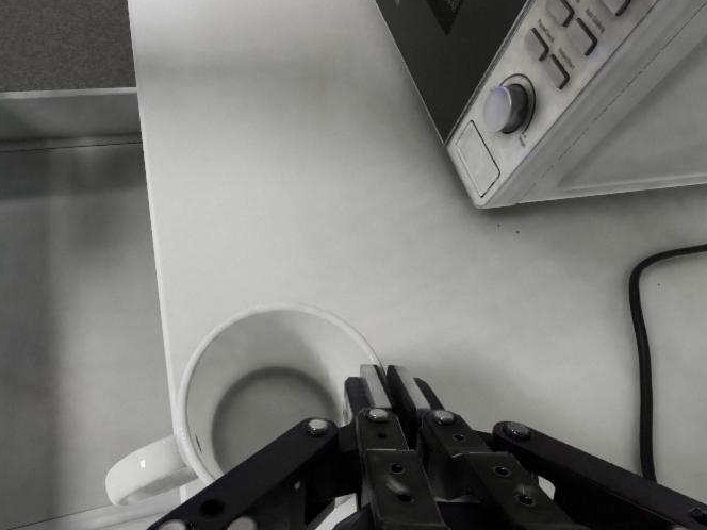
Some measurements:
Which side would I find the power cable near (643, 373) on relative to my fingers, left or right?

right

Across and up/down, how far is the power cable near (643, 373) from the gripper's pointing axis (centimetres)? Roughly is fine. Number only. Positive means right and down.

[23, 5]

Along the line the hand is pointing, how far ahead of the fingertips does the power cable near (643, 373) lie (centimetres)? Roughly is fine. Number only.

14

